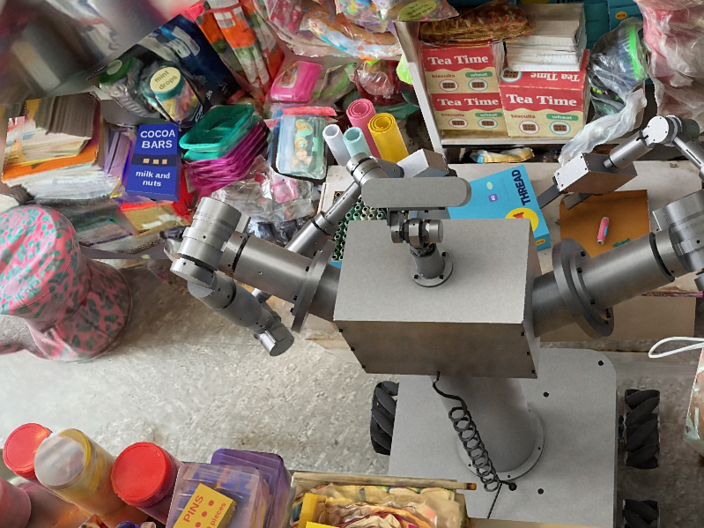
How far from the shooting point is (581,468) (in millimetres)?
2205

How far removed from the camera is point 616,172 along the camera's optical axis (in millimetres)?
2091

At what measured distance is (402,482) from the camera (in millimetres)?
1738

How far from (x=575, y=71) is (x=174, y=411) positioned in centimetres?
143.8

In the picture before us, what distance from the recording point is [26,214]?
2828 millimetres

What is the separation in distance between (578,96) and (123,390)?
5.043 ft

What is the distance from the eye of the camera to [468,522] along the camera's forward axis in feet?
5.51

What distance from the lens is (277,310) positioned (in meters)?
2.80

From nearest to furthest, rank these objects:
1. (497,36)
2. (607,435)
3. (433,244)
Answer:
(433,244), (497,36), (607,435)

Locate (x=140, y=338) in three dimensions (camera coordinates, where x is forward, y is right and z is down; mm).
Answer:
(3006, -611, 214)

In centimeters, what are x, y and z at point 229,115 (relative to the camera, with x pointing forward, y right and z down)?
(271.6, -32.0, -38.6)

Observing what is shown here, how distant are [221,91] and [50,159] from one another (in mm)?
484

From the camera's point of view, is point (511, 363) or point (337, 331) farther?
point (337, 331)

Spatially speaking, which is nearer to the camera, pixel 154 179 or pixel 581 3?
pixel 581 3

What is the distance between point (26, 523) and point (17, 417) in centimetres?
116.1

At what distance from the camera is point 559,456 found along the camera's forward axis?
2.23 meters

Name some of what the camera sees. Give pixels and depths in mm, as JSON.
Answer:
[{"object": "clear plastic pouch", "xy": [303, 157], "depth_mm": 2525}, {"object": "pink teal patterned cylinder", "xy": [46, 258], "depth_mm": 2744}]

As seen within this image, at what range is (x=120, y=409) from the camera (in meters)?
2.91
